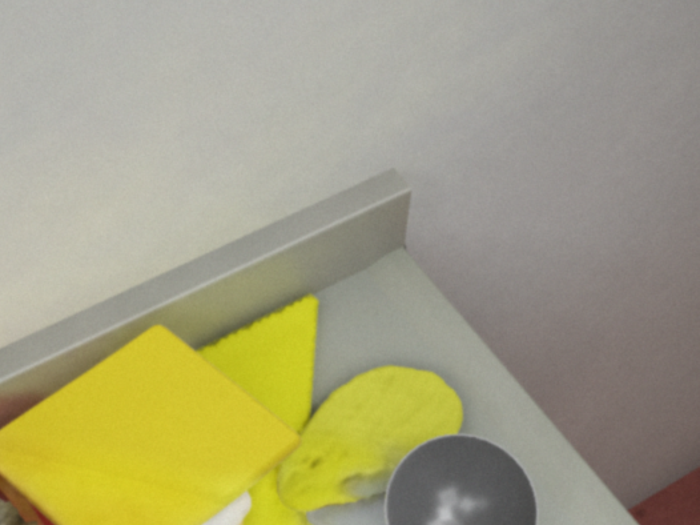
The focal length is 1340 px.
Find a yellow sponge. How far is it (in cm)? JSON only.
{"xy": [148, 441], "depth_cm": 73.8}
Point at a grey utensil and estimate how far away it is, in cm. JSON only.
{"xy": [473, 492], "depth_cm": 77.8}
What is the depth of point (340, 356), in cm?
84.6
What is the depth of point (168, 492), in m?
0.727
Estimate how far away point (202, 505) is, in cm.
72.4
